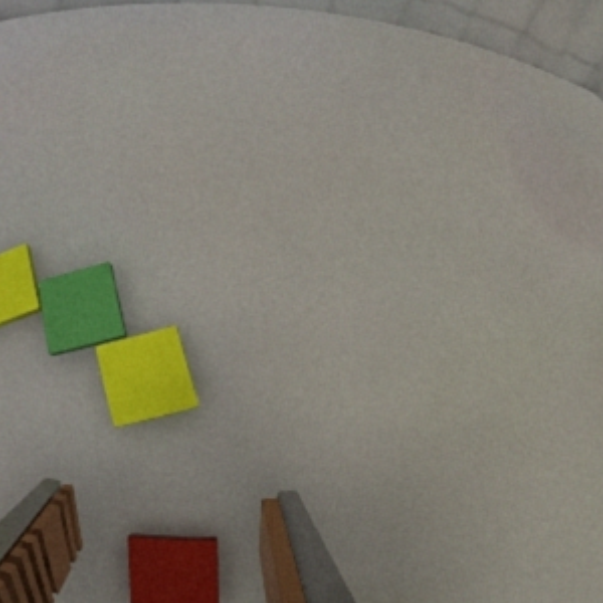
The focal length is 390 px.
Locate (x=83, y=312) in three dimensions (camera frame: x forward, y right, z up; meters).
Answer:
(0.103, -0.064, -0.005)

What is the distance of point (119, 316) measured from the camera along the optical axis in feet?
0.35

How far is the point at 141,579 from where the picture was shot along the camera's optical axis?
0.09 m

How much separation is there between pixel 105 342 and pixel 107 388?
0.048ft

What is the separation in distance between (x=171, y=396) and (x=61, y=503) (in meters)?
0.05

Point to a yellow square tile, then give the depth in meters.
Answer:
(145, 360), 0.104 meters

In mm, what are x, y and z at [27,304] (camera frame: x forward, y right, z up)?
(99, -84, -3)

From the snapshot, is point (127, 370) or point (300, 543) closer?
point (300, 543)

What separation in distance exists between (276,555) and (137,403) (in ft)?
0.21

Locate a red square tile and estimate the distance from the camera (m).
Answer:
(159, 583), 0.086 m

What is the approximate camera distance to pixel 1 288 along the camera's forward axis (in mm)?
98

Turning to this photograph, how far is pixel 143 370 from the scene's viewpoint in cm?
10.3

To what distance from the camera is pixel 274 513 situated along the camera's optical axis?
0.06 meters

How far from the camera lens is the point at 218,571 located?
91 millimetres

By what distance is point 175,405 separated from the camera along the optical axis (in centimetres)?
10.2

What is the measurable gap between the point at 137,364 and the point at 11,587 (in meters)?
0.07

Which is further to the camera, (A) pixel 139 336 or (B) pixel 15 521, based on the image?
(A) pixel 139 336

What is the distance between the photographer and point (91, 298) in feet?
0.34

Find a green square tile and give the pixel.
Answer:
(75,322)

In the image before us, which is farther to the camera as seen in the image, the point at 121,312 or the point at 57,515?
the point at 121,312
